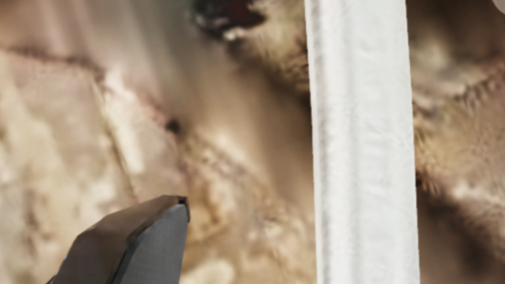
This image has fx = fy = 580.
Question: Is the gap between the fingertips and the steel double ended wrench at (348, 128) smaller than 10 mm? True or false?
Answer: false

Question: How far past the fingertips, in the pointing direction, is the spot at (349, 231)?
Answer: 6 mm

Question: How far do the fingertips need to slide left or right to match up with the spot at (349, 231)?
Answer: left by 3 mm

